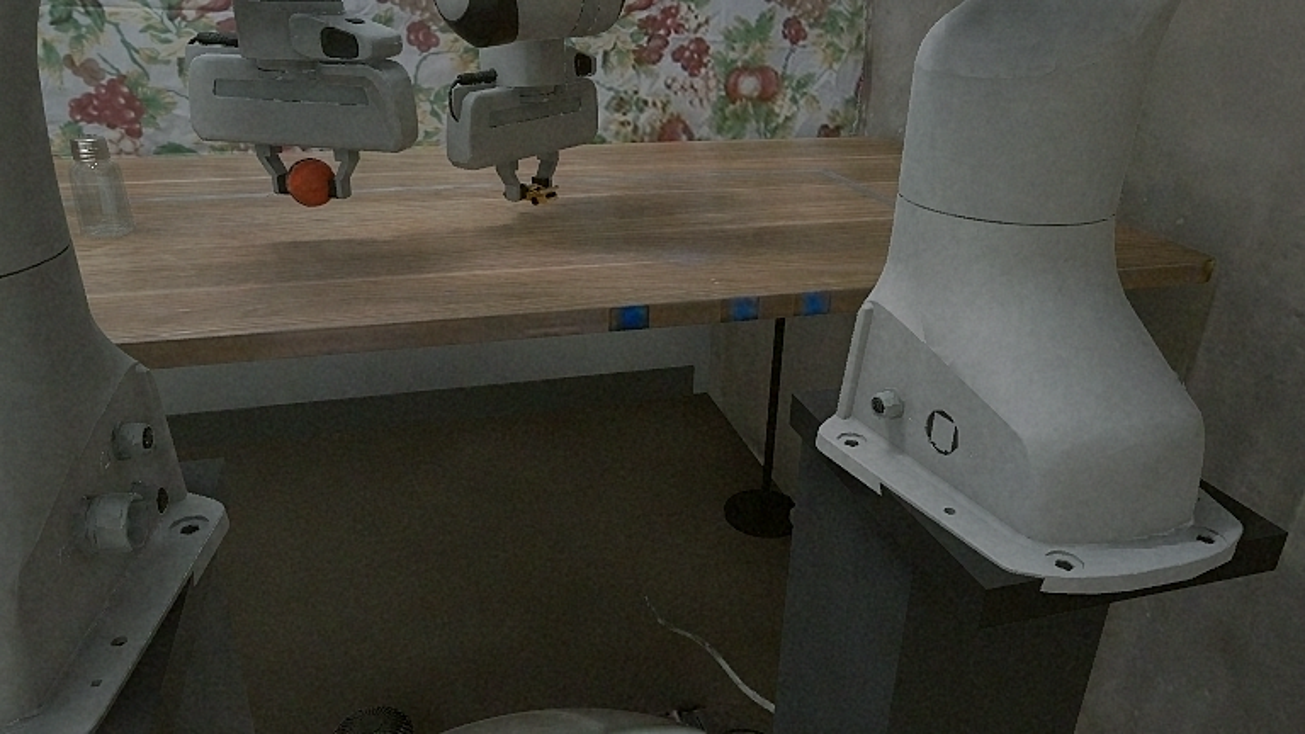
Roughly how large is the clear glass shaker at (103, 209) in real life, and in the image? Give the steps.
Physical size ≈ 7.6 cm
Opposite edges: (94, 161), (109, 237)
Size in pixels = sqrt((109 - 94)^2 + (237 - 161)^2) = 77 px
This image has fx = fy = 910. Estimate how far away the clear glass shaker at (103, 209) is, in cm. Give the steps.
Distance = focal length * physical size / size in pixels = 910 * 7.6 / 77 = 89.8 cm
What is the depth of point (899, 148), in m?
1.472
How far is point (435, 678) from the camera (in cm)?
154.5
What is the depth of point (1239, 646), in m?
0.948
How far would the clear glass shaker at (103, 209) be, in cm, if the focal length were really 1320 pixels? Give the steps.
Distance = focal length * physical size / size in pixels = 1320 * 7.6 / 77 = 130.3 cm
